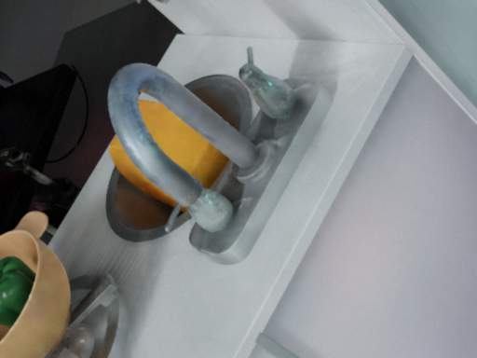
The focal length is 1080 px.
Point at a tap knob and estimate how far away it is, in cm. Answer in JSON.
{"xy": [213, 208], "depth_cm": 77.3}
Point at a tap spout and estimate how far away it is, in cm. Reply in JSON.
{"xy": [229, 142], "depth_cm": 77.7}
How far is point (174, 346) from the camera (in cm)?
77.8
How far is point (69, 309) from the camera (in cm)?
84.2
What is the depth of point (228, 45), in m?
0.951
